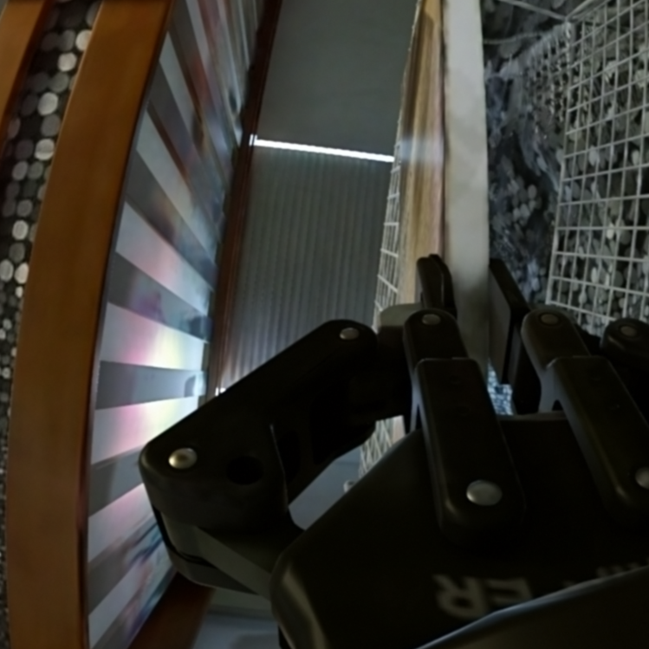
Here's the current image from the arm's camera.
Input: Please report the distance between the lens and the white wire shelf rack at (580, 19). Round it.
Output: The camera is 52 centimeters from the white wire shelf rack at (580, 19).
Input: Identify the one closer to the camera: the brown rectangular slab at (455, 148) or the spot at (266, 465).
Output: The spot at (266, 465) is in front.
Input: depth of the spot at (209, 535)
Round it.
Output: Its depth is about 8 centimeters.
Input: Report the depth value at the spot at (392, 477). Round it.
Output: Its depth is about 9 centimeters.
Input: I'd like the distance from the camera to the spot at (94, 353). Round it.
Output: The spot at (94, 353) sits about 57 centimeters away.
